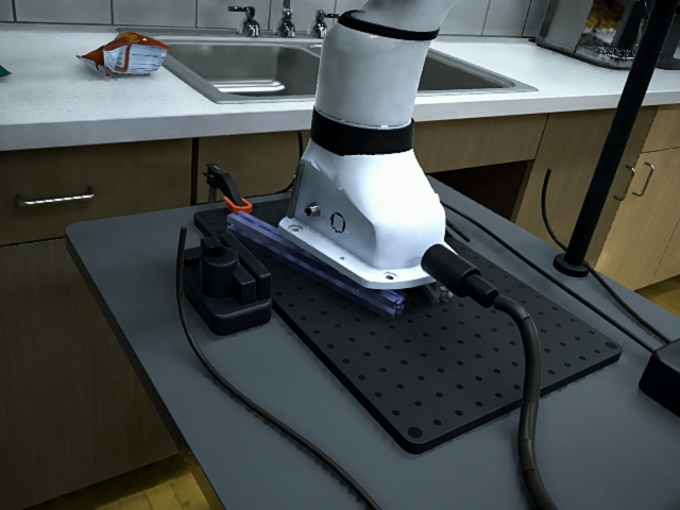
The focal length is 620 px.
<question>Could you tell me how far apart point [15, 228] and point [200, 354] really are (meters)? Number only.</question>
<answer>0.52</answer>
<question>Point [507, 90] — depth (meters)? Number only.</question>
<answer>1.41</answer>
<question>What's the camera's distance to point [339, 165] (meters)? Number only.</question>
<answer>0.66</answer>
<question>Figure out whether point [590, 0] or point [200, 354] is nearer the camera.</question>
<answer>point [200, 354]</answer>
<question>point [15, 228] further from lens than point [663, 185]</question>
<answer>No</answer>
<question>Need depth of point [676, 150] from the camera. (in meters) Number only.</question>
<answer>1.97</answer>
